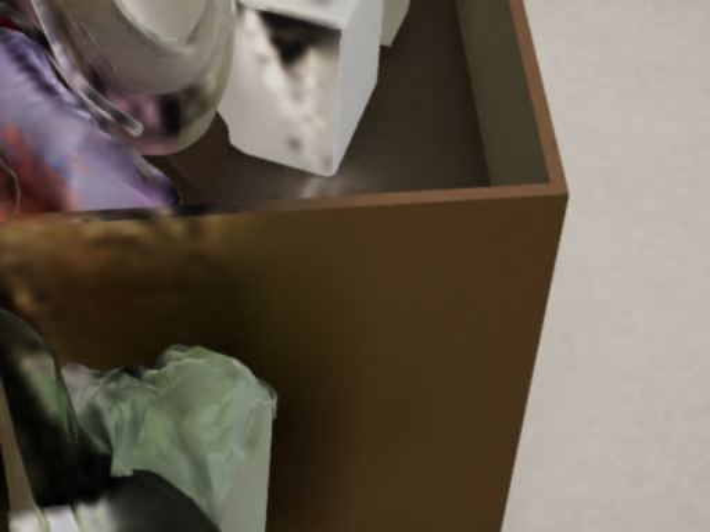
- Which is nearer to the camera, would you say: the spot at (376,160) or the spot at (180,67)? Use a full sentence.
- In the comparison between the spot at (376,160) and the spot at (180,67), the closer to the camera is the spot at (180,67).
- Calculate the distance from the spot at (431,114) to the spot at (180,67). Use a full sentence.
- Between the spot at (431,114) and the spot at (180,67), the distance is 178 millimetres.
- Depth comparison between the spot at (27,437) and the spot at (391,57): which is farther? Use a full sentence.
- When the spot at (27,437) and the spot at (391,57) are compared by camera distance, the farther is the spot at (391,57).
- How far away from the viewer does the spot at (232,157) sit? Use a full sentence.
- The range from the camera to the spot at (232,157) is 701 millimetres.
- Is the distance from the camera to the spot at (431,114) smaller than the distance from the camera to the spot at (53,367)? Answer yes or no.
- No
